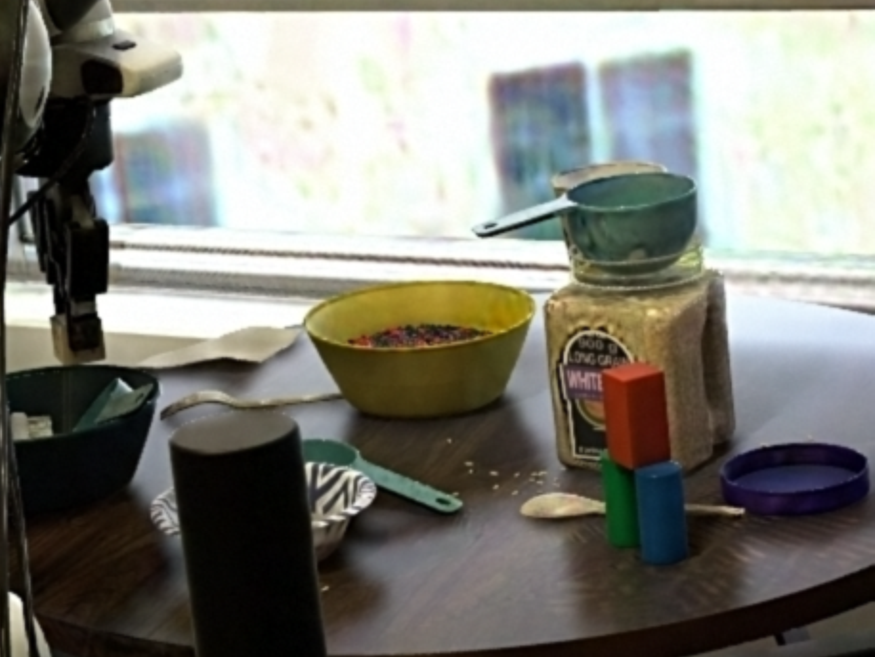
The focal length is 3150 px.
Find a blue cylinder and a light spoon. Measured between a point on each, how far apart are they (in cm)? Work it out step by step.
Blue cylinder: at (667, 549), depth ≈ 197.2 cm
Light spoon: at (564, 503), depth ≈ 208.2 cm
Gap in the image plane ≈ 5.9 cm
Depth gap = 208.2 - 197.2 = 11.0 cm
Total distance = sqrt(gap in the image plane^2 + depth gap^2) = sqrt(5.9^2 + 11.0^2) = 12.5 cm
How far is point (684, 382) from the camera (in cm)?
211.8
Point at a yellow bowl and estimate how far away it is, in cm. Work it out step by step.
Pixel: (478, 361)
Opposite edges: (319, 355), (523, 343)
Apparent size = sqrt((523 - 319)^2 + (355 - 343)^2) = 204 px
Physical size ≈ 15.0 cm
Distance = focal length * physical size / apparent size = 3150 * 15.0 / 204 = 231.6 cm
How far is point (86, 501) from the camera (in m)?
2.203
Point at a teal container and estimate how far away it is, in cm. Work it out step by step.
Pixel: (652, 228)
Opposite edges: (502, 216), (697, 216)
Apparent size = 697 - 502 = 195 px
Physical size ≈ 13.0 cm
Distance = focal length * physical size / apparent size = 3150 * 13.0 / 195 = 210.0 cm
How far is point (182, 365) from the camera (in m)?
2.525
